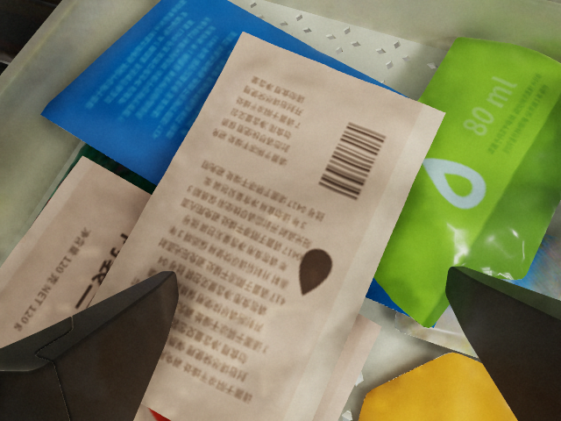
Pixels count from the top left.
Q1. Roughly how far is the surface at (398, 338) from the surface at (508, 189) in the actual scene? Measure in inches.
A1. about 2.9 inches

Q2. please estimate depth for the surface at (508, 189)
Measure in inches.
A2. about 5.2 inches

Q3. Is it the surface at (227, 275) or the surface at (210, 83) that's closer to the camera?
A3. the surface at (227, 275)

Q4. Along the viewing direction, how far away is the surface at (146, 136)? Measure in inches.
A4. about 5.6 inches

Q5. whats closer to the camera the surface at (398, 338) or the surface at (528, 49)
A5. the surface at (398, 338)

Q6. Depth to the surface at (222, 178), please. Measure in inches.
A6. about 4.8 inches

